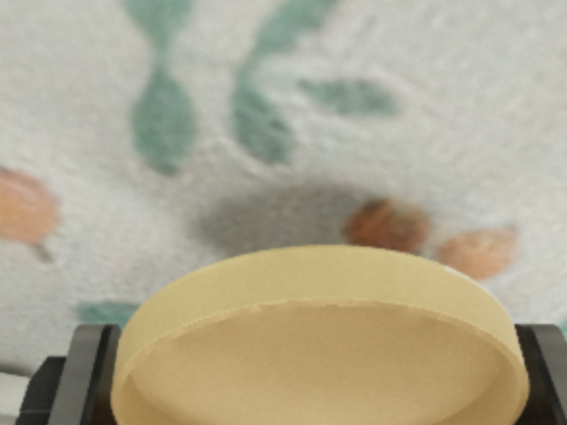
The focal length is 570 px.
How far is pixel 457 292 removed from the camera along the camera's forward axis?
0.282 feet

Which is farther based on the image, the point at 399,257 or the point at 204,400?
the point at 204,400

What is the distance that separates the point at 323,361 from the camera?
0.354ft

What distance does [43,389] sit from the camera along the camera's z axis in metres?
0.098

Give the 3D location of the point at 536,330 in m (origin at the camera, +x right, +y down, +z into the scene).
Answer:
(0.045, 0.021, 0.103)

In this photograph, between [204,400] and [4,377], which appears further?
[4,377]

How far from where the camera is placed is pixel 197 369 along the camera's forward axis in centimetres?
10.9

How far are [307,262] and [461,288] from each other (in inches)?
0.95

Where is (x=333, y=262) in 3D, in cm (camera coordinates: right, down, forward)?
(0.7, 0.7, 8.2)

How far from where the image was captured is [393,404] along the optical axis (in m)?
0.121

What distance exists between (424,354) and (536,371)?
0.019 metres

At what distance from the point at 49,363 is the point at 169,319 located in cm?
3.2

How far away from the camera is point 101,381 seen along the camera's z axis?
96 mm

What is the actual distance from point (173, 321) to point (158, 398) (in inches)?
1.61

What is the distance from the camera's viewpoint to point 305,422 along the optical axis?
0.126 meters

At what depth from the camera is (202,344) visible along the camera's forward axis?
103 mm

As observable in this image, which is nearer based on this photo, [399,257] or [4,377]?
[399,257]

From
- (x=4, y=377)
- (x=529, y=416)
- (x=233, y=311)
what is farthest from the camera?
(x=4, y=377)

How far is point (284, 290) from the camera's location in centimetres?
8.0

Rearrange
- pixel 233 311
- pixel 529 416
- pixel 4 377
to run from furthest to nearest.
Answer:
pixel 4 377 → pixel 529 416 → pixel 233 311

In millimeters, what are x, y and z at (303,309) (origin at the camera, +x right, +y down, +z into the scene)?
(3, 16, 95)

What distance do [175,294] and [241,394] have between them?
0.039 meters

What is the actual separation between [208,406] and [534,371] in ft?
0.210
